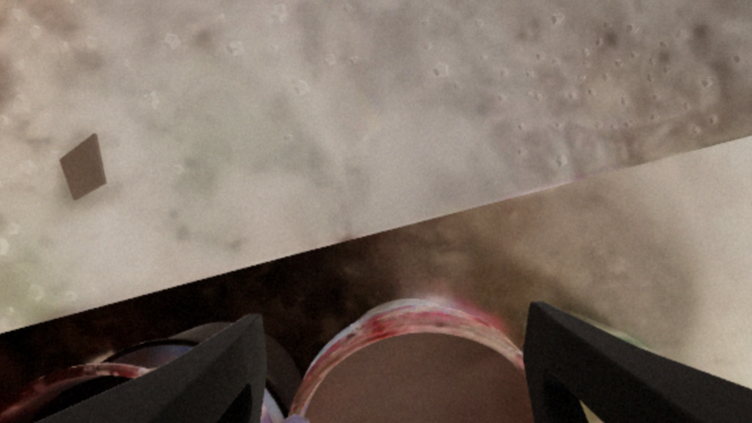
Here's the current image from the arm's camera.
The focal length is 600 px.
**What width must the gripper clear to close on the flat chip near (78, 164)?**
1.7 cm

